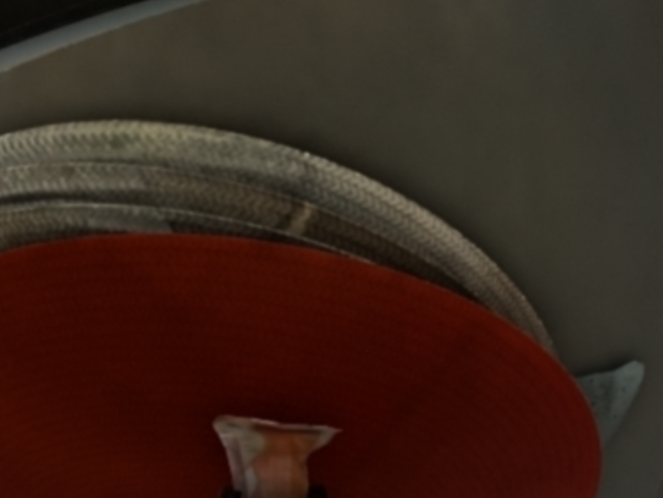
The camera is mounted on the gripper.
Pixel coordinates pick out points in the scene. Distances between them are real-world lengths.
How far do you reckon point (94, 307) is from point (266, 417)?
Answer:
2.6 inches
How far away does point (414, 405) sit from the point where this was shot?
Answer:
6.1 inches
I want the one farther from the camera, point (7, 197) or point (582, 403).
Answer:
Point (582, 403)
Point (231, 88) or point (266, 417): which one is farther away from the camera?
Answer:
Point (266, 417)
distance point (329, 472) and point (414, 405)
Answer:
1.6 inches
